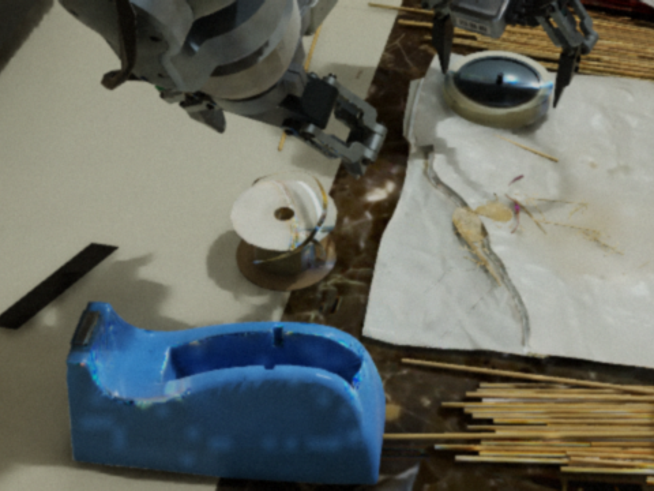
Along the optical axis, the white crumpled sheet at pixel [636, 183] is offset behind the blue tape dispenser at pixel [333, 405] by 244 mm.
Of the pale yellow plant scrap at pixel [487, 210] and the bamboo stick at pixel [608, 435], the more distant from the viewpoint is the pale yellow plant scrap.
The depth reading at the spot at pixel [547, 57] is 1006 mm.
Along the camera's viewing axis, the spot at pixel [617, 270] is 809 mm out.
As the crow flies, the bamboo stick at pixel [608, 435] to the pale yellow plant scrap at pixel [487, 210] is 219 mm.
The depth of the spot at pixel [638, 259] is 818 mm.
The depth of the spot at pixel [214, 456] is 670 mm.
